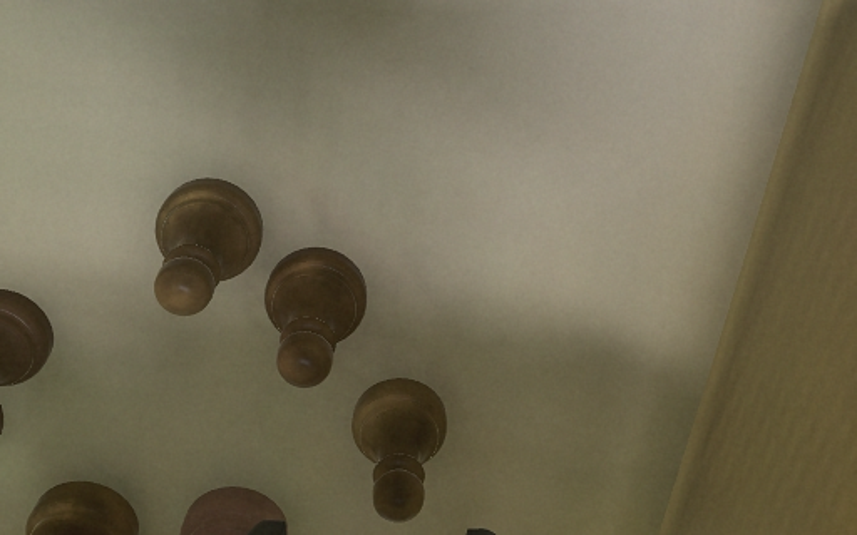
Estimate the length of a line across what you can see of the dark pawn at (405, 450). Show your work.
Real size: about 1.1 cm
Opposite edges: (360, 450), (440, 450)
Size in pixels = 440 - 360 = 80 px
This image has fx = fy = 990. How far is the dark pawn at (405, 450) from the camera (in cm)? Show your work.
Distance = focal length * real size / size in pixels = 990 * 1.1 / 80 = 13.6 cm
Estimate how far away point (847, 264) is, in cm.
10.2
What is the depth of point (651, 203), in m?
0.125
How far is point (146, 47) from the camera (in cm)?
11.6
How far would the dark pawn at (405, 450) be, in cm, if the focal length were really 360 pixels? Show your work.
Distance = focal length * real size / size in pixels = 360 * 1.1 / 80 = 5.0 cm
